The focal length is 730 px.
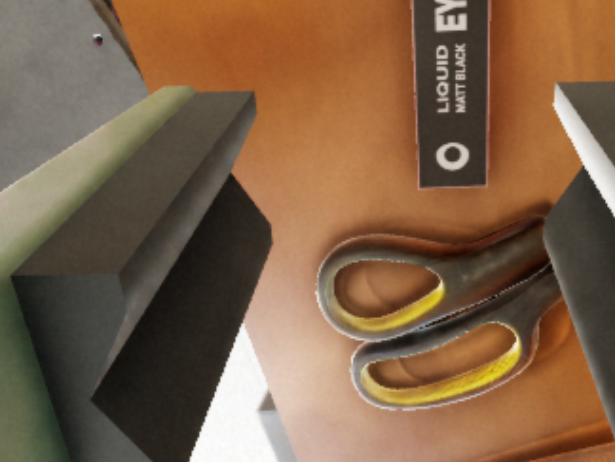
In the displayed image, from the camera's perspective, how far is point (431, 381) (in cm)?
29.3

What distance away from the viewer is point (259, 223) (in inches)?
3.92

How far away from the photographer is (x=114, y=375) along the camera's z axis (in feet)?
0.196

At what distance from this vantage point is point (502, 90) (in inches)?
9.34

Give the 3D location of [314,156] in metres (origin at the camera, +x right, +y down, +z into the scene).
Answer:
(0.003, -0.025, 0.265)

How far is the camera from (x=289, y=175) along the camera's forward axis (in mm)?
271

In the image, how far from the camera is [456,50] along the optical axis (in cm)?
21.4

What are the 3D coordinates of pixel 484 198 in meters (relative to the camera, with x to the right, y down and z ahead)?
(0.063, -0.011, 0.254)

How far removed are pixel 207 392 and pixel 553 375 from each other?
23.5 cm

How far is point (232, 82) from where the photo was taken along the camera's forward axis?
26.2 cm

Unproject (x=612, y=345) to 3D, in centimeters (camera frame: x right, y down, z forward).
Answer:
(2.9, 1.1, 6.6)

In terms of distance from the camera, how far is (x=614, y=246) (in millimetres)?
75

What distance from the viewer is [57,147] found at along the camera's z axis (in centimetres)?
74.7
